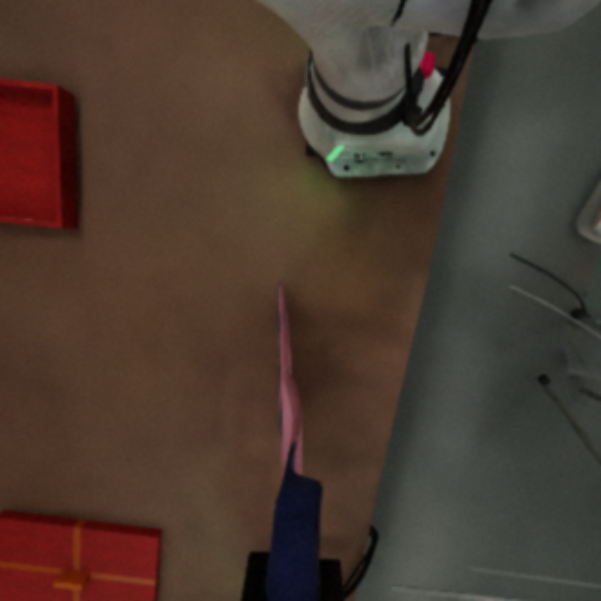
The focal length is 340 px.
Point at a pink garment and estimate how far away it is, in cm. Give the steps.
Position in the image: (299, 498)
Endpoints: (273, 526), (320, 527)
Apparent size = √((320 − 273)² + (527 − 526)²) = 47 px
Real size ≈ 1.2 cm
Distance from the camera = focal length × real size ÷ apparent size = 340 × 1.2 ÷ 47 = 8.7 cm
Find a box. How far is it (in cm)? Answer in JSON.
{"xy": [4, 144], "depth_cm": 55.1}
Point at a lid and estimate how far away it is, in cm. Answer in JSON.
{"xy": [84, 576], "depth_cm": 68.2}
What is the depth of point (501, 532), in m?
1.529
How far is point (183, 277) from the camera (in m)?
0.595
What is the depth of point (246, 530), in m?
0.693
